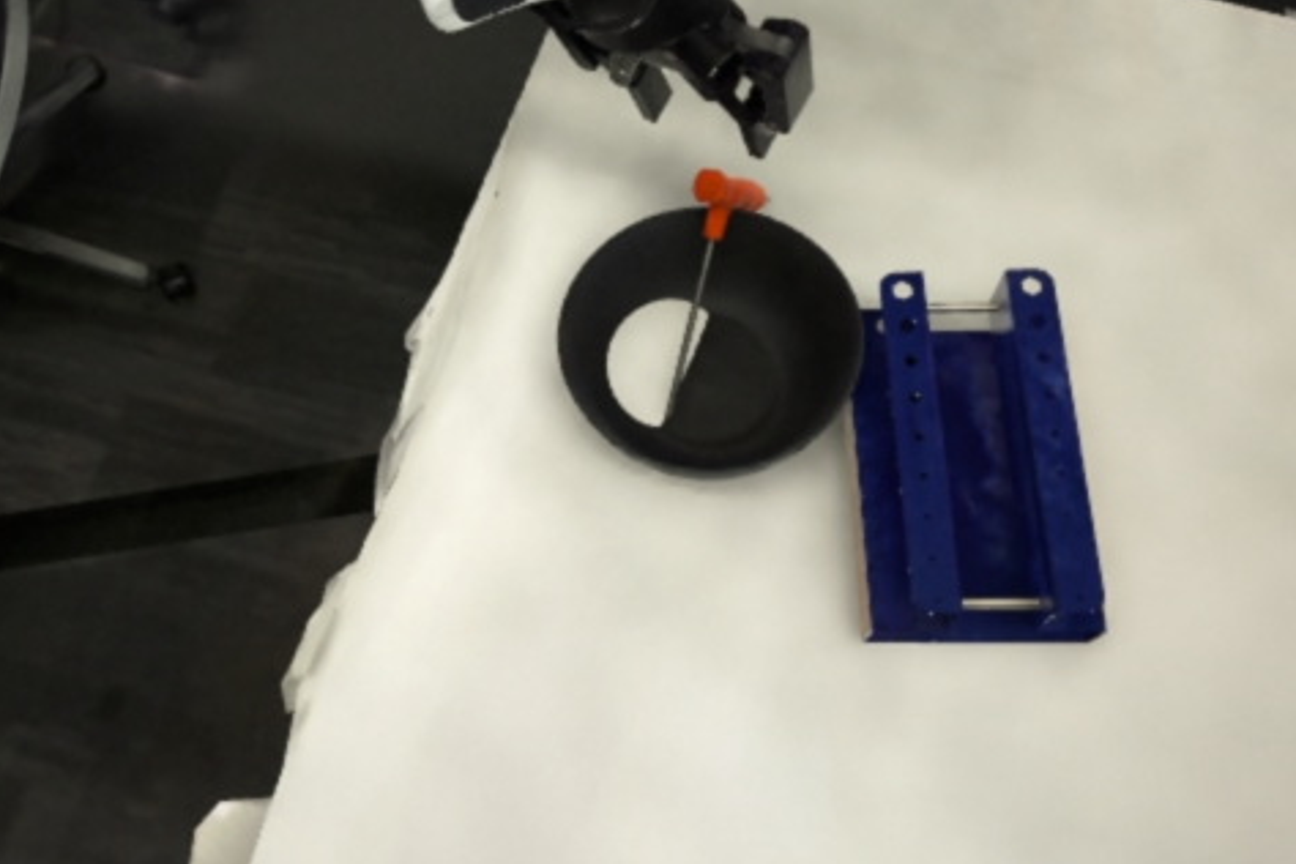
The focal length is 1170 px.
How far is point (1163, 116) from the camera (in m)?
0.767
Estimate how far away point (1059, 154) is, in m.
0.763
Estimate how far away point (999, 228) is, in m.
0.746
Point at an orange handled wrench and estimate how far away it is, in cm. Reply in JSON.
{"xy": [739, 195], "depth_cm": 68.2}
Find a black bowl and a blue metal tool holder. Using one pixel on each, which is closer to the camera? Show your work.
Black bowl: at (788, 315), depth ≈ 71.9 cm
Blue metal tool holder: at (952, 556), depth ≈ 58.5 cm
Depths: 58.5 < 71.9
Closer: blue metal tool holder
